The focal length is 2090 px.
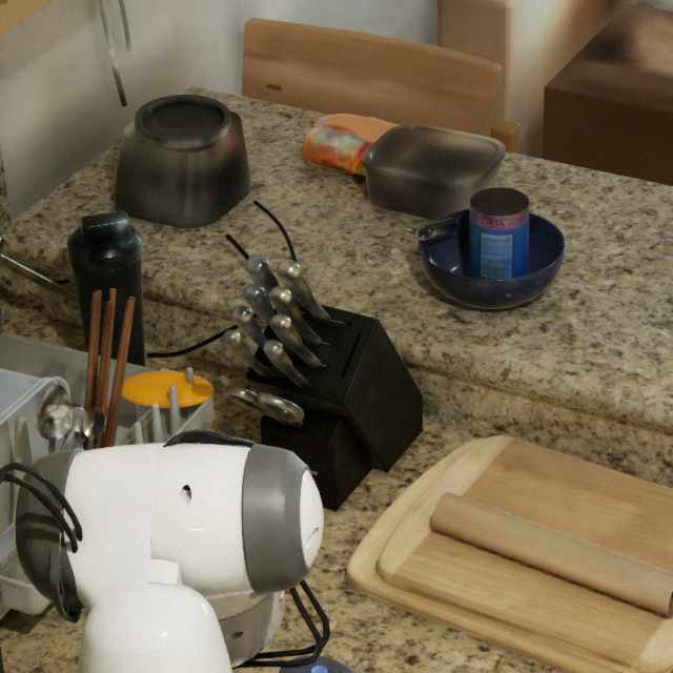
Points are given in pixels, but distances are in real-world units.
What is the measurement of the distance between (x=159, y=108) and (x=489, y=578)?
876 millimetres

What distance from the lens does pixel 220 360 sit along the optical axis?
2.658m

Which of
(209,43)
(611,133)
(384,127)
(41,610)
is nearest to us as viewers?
(41,610)

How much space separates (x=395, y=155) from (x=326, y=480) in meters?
0.556

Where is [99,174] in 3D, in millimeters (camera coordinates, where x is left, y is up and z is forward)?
(324, 222, 2860)

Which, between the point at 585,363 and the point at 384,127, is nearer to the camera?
the point at 585,363

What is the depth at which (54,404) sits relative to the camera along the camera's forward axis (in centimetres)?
220.9

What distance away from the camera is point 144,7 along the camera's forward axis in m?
2.943

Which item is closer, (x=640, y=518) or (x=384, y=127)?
(x=640, y=518)

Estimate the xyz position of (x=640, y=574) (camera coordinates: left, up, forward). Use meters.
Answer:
(-0.315, -0.247, 2.164)

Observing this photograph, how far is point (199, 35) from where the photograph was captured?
121.91 inches

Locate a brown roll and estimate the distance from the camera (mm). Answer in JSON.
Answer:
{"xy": [590, 566], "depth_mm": 2188}

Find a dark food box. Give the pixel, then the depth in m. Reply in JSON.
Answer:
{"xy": [424, 170], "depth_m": 2.705}

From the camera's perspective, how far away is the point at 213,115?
2758mm

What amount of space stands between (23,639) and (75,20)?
939 mm

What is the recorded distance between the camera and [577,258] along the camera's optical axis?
8.631 ft

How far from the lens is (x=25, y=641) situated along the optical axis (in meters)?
2.220

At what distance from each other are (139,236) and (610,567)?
73.9 cm

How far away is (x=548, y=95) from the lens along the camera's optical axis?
11.816ft

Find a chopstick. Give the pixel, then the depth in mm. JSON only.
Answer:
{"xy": [103, 350], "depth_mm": 2246}

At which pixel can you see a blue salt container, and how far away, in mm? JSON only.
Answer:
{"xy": [504, 210], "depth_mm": 2482}

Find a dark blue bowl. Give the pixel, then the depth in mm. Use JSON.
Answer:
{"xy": [547, 240], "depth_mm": 2586}
